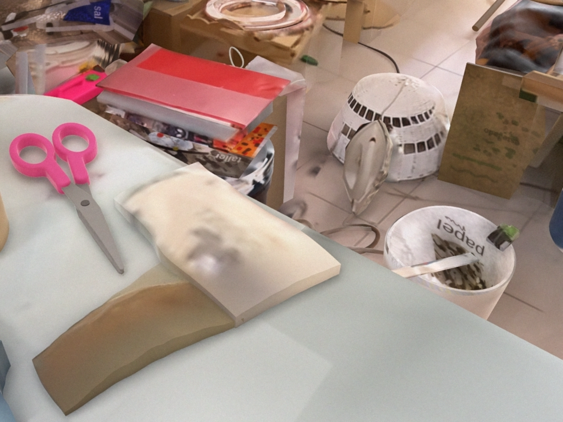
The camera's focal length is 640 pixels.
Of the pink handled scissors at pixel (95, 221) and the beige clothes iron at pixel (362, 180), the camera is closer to the pink handled scissors.
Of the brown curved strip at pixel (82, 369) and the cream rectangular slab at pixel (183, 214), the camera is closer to the brown curved strip.
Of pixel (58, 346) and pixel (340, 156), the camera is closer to pixel (58, 346).
